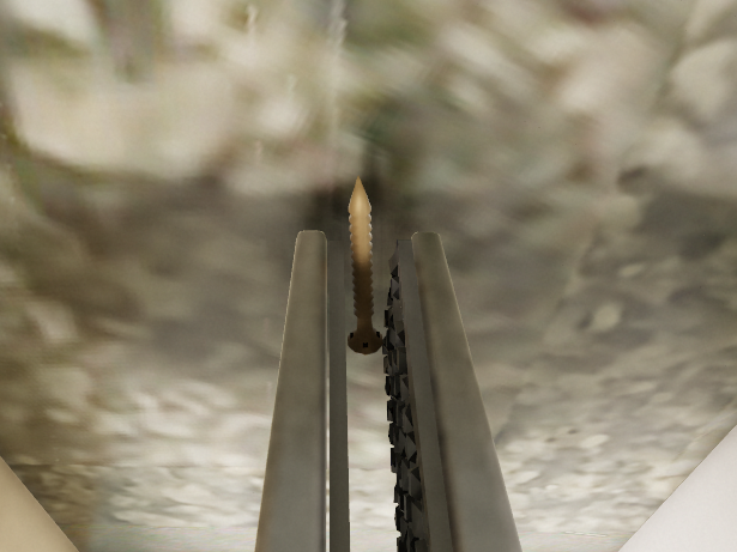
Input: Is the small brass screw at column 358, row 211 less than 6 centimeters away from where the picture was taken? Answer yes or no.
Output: No.
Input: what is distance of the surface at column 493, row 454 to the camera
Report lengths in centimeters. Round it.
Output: 7 centimeters.
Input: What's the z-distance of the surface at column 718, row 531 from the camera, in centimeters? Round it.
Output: 17 centimeters.
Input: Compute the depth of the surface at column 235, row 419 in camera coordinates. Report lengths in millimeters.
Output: 157 millimeters.
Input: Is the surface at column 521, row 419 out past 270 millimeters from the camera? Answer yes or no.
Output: No.
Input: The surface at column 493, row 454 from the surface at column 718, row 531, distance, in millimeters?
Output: 134 millimeters.
